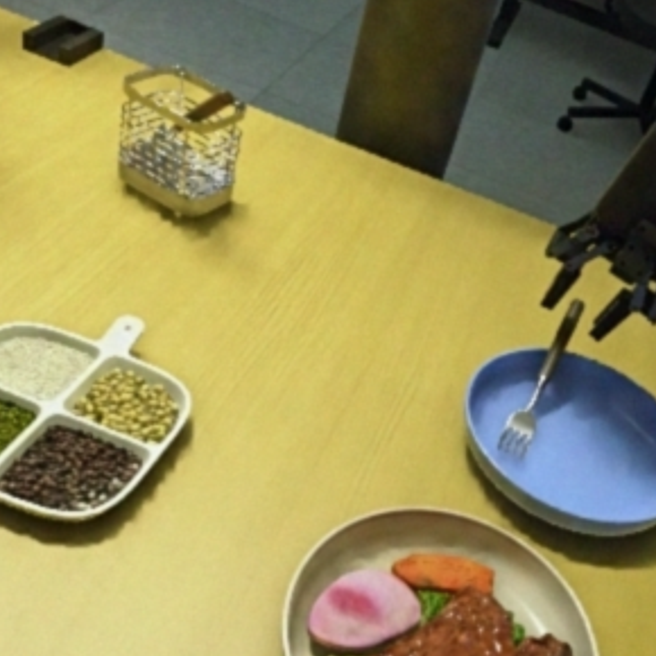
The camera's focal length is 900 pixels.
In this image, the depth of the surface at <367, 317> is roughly 853 millimeters.
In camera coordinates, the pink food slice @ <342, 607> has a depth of 573 millimeters.
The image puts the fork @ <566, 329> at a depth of 811 millimeters.
